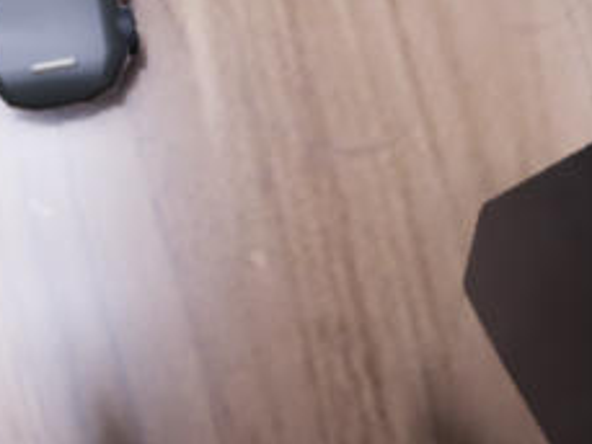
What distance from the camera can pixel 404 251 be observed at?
5.84 inches

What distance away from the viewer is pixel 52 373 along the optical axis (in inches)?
5.16

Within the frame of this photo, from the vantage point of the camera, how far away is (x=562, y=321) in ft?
0.19

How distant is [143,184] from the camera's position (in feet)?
0.46

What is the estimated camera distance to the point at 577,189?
5.5 cm

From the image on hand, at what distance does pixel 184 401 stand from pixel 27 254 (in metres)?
0.04

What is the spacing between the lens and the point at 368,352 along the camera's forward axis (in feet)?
0.47

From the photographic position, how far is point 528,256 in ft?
0.21

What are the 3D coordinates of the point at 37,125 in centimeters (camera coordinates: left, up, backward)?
(5.5, 2.0, -13.6)

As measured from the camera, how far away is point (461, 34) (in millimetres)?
158

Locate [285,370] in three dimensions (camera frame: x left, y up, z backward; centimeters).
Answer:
(0.2, -3.1, -14.0)

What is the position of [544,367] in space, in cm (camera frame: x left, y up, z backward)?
(-2.4, -1.4, -6.1)

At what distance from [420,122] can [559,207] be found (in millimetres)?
97

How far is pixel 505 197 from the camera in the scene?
2.72 inches
